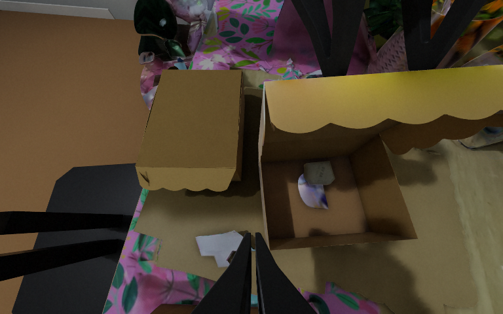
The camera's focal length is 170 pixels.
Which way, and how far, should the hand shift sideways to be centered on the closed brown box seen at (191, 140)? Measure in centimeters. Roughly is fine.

Roughly 7 cm to the left for the closed brown box seen at (191, 140).

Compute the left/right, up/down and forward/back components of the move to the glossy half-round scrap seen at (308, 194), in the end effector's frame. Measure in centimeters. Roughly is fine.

In the tool frame, the offset from the fingertips to the glossy half-round scrap seen at (308, 194) is 8 cm to the right, 4 cm down and 12 cm forward.

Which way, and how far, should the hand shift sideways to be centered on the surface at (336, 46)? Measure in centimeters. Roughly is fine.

Roughly 4 cm to the right for the surface at (336, 46).

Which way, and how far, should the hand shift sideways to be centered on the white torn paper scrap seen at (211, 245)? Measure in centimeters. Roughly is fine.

Roughly 5 cm to the left for the white torn paper scrap seen at (211, 245).

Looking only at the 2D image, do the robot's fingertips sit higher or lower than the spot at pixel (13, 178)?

The robot's fingertips are lower in the 2D image.

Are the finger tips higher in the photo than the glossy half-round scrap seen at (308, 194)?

No.

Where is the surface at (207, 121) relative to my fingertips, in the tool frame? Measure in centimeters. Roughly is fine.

The hand-frame displacement from the fingertips to the surface at (207, 121) is 5 cm to the left, 6 cm up and 13 cm forward.

